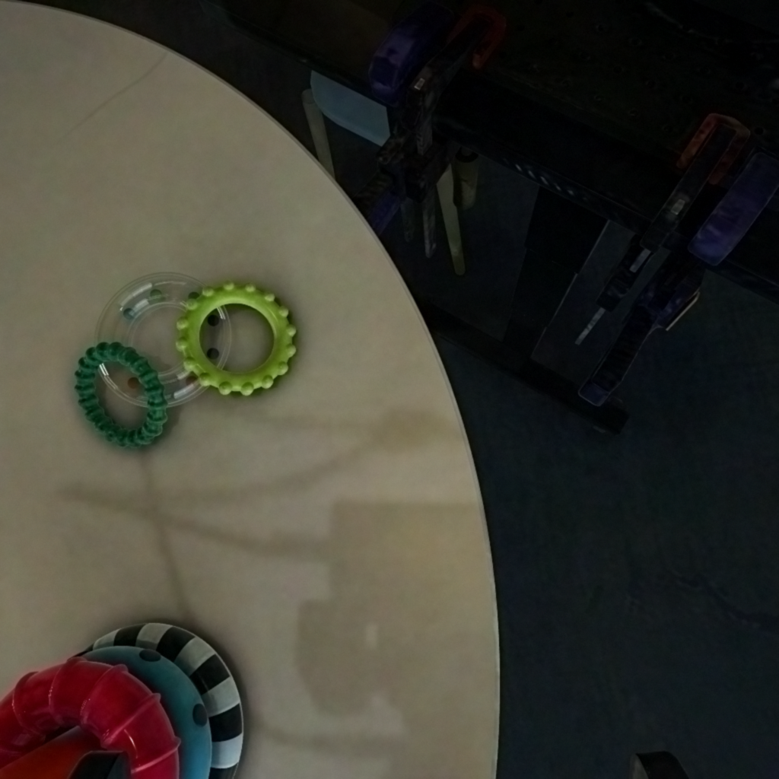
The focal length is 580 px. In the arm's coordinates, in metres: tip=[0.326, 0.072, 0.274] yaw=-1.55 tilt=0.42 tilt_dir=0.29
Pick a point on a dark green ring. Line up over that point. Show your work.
Dark green ring: pixel (148, 377)
Spot straight below the gripper: (430, 593)
Offset right in the image ≈ -0.152 m
Offset up in the image ≈ 0.115 m
Image right, in the arm's axes = (cos(yaw), sin(yaw)) = (cos(-1.55), sin(-1.55)) = (0.021, -1.000)
Image up, in the arm's axes = (-sin(yaw), cos(yaw)) = (1.000, 0.021)
Move = offset right × image right + offset up × image up = -0.152 × (0.021, -1.000) + 0.115 × (1.000, 0.021) = (0.112, 0.154) m
New position = tip + move = (0.326, 0.072) + (0.112, 0.154) = (0.438, 0.226) m
Length of the move = √(0.112² + 0.154²) = 0.190 m
Lined up to begin with (within 0.02 m)? 0.190 ≥ 0.02, so no
